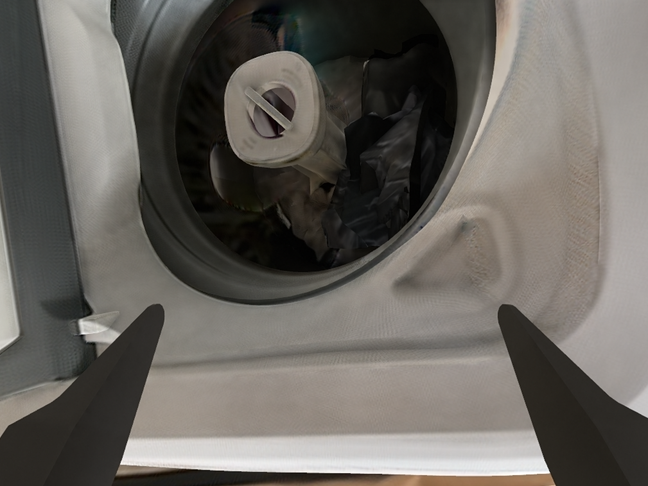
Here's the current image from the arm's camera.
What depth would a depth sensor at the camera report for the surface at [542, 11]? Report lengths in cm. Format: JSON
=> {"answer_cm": 18.7}
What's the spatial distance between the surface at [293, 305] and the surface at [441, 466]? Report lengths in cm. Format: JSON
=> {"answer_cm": 15.3}
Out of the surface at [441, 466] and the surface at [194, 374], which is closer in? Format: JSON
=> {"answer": "surface at [441, 466]"}
